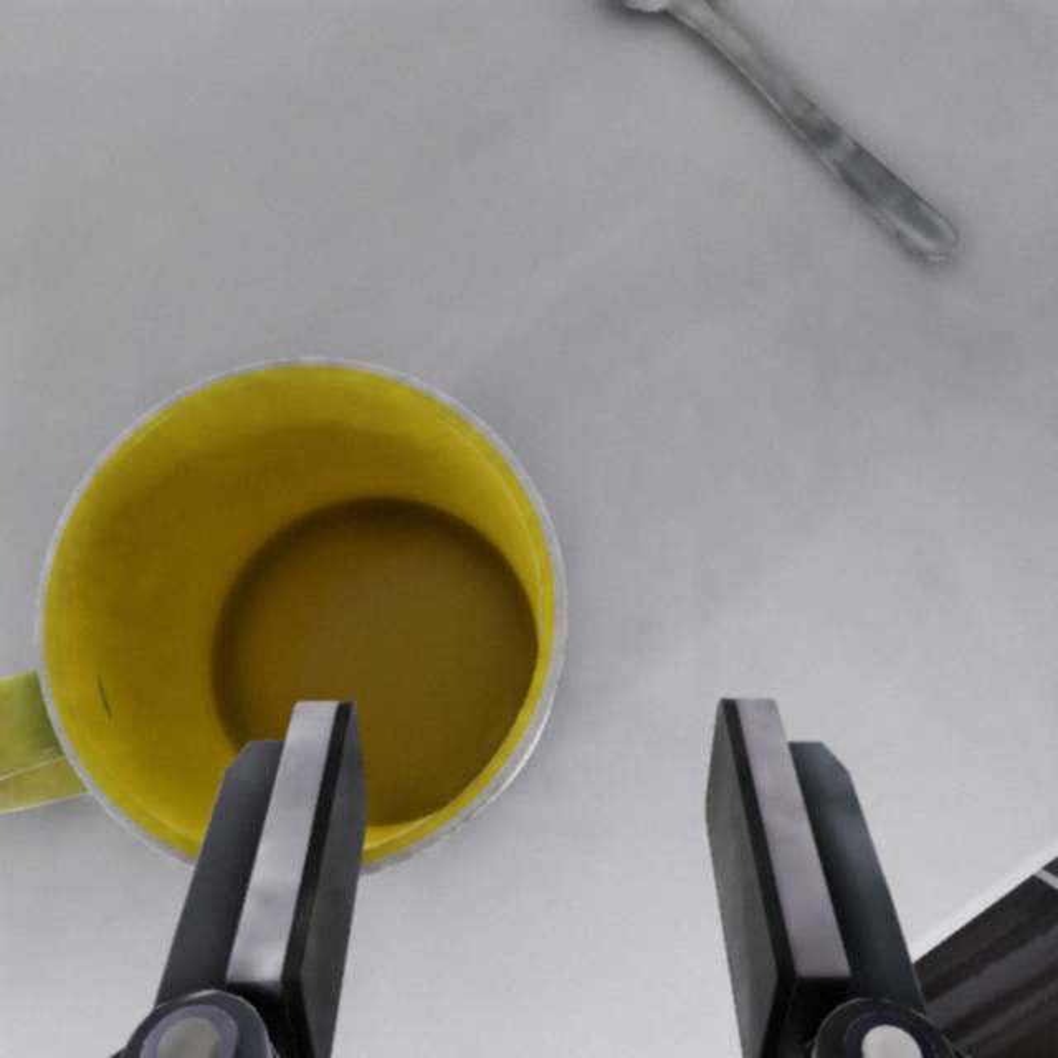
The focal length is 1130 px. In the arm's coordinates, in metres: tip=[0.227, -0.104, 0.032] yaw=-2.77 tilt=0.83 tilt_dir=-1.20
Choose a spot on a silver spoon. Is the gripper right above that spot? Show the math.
Silver spoon: at (924, 222)
Spot straight below the gripper: (536, 751)
Offset right in the picture ≈ 0.098 m
Offset up in the picture ≈ 0.130 m
Picture right, in the arm's axes = (cos(yaw), sin(yaw)) = (cos(-2.77), sin(-2.77)) = (-0.932, -0.363)
Picture up, in the arm's axes = (-sin(yaw), cos(yaw)) = (0.363, -0.932)
Move = offset right · picture right + offset up · picture up = 0.098 · (-0.932, -0.363) + 0.130 · (0.363, -0.932) = (-0.044, -0.157) m
New position = tip + move = (0.227, -0.104) + (-0.044, -0.157) = (0.183, -0.261) m
Length of the move = √((-0.044)² + (-0.157)²) = 0.163 m
Lined up (within 0.02 m)? 0.163 ≥ 0.02, so no
